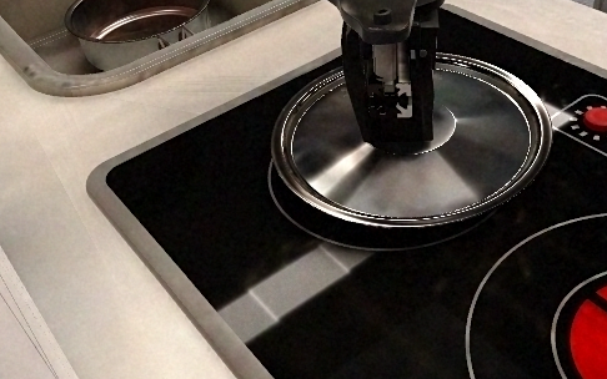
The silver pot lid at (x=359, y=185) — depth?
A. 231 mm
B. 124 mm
A
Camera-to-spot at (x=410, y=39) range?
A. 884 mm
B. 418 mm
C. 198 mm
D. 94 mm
C
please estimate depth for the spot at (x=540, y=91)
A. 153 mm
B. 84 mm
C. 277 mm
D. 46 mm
C
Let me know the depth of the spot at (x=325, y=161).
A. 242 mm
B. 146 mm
A
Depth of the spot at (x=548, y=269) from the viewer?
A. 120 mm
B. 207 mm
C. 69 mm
B
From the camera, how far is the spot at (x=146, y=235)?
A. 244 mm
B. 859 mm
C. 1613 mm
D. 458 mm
A
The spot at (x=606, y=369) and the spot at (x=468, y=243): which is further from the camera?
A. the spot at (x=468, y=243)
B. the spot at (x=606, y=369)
A
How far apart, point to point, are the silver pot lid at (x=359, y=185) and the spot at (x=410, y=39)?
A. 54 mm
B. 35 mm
A
